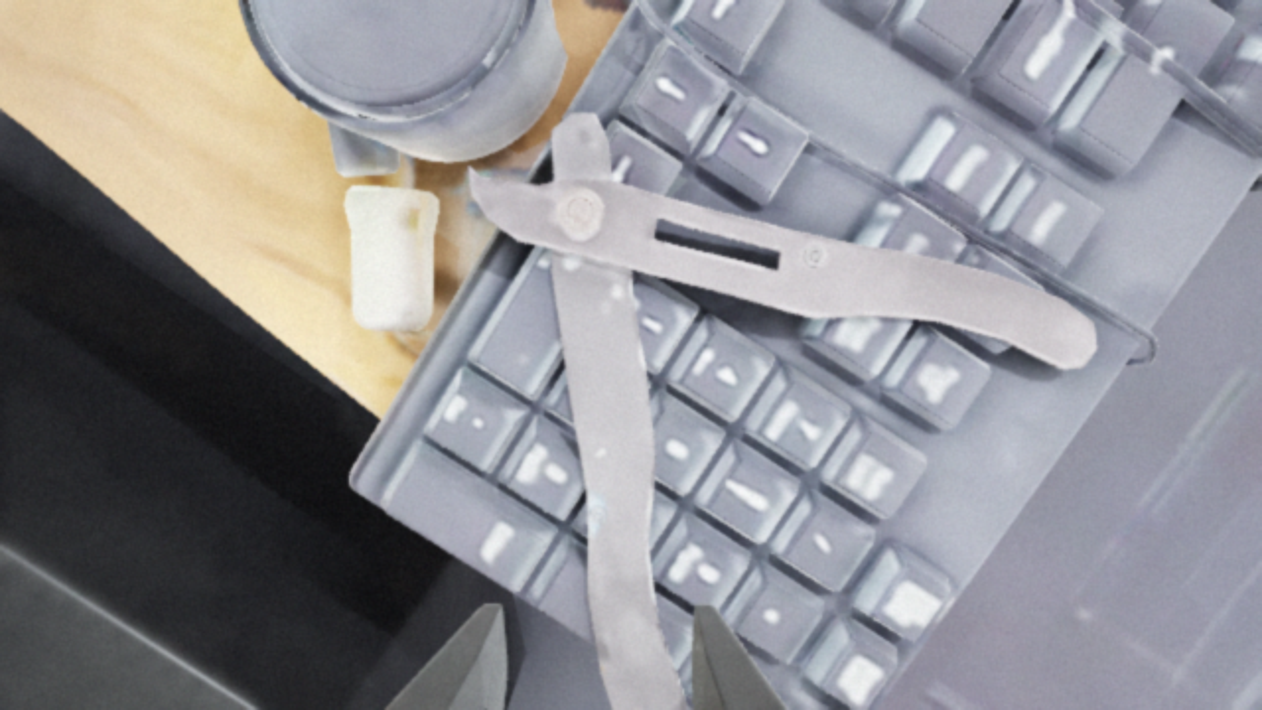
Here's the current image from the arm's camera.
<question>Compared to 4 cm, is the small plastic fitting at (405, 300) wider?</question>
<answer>Nope.</answer>
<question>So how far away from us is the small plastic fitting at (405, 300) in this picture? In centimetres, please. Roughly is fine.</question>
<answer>Approx. 16 cm.</answer>
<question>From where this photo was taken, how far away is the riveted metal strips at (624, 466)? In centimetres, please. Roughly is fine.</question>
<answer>Approx. 15 cm.</answer>
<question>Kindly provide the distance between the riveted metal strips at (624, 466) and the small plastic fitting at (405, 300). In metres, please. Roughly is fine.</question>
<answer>Approx. 0.06 m.</answer>
